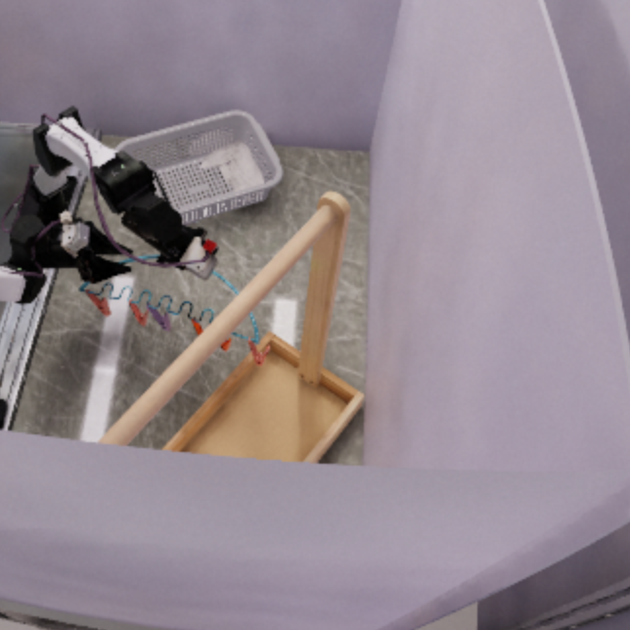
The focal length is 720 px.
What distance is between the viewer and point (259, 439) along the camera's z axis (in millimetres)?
1406

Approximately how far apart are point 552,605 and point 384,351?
0.550 metres

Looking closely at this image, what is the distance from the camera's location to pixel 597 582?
79.5 centimetres

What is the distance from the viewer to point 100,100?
5.658ft

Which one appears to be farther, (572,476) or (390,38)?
(390,38)

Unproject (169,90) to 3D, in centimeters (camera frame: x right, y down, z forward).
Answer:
(-35.6, -54.8, 168.9)

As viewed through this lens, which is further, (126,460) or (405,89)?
(405,89)

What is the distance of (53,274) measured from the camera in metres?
1.580

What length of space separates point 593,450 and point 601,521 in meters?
0.047

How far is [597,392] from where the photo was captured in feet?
1.420

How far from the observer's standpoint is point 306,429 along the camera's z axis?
4.672 feet

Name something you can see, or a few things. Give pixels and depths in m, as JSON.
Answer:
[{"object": "wooden garment rack", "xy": [319, 405], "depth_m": 1.452}, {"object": "plastic basket", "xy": [218, 202], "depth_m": 1.579}]

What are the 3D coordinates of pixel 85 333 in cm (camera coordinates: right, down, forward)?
(-49.2, 4.5, 150.1)

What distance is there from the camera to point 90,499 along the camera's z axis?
1.496ft

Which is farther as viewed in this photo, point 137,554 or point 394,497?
point 137,554

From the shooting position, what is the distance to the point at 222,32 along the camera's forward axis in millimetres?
1533

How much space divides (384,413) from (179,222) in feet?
1.541

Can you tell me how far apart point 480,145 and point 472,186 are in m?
0.048
